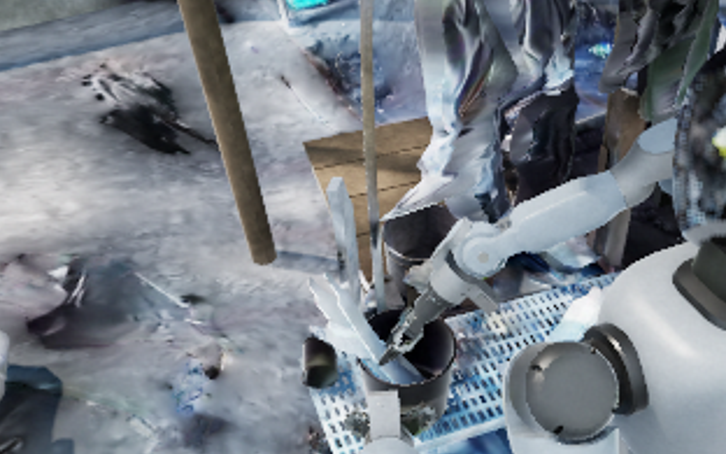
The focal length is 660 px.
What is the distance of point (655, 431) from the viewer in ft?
2.352

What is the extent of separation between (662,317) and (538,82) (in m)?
0.579

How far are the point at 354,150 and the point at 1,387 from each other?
4.236 feet

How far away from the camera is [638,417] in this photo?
729 millimetres

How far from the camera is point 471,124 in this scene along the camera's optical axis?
1.188 meters

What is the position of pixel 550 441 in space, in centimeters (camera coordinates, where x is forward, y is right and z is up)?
(66.5, 19.1, -21.8)

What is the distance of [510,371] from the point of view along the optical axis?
0.736 meters

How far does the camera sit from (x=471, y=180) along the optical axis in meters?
1.226

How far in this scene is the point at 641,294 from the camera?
70.7 cm

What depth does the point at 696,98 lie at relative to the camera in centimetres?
60.9

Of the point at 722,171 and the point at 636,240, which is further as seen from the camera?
the point at 636,240

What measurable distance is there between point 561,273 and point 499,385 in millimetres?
397

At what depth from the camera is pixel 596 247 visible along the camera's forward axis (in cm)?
166.4

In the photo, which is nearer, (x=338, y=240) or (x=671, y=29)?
(x=671, y=29)

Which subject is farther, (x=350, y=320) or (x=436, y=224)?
(x=436, y=224)

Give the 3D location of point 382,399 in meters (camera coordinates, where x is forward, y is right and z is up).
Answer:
(0.916, 0.028, -0.240)

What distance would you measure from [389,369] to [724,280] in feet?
2.399
